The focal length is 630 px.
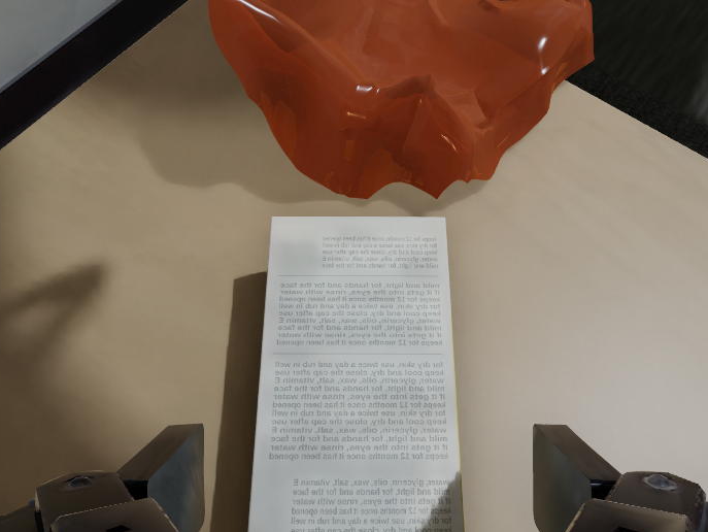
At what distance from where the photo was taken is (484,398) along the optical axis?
0.639ft

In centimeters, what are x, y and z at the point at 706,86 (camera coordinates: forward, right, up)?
(121.5, 68.6, 35.0)

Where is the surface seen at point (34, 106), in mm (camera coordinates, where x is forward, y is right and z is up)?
(1169, -588, 293)

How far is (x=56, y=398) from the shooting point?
7.74 inches

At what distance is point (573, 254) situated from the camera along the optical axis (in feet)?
0.706

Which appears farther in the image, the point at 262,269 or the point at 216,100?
the point at 216,100

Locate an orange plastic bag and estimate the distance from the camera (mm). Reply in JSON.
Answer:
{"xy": [321, 31], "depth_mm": 226}

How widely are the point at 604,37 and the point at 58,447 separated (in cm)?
133.9

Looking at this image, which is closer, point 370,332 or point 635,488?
point 635,488

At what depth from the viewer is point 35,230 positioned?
222 millimetres

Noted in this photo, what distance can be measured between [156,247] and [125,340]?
34 mm

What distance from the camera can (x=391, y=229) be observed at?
0.595ft

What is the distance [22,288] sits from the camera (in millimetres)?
212

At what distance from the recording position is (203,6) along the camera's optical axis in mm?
266

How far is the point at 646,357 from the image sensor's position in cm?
19.9

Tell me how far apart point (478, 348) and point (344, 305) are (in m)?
0.054

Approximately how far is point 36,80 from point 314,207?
1116 mm

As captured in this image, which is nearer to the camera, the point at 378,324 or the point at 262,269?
the point at 378,324
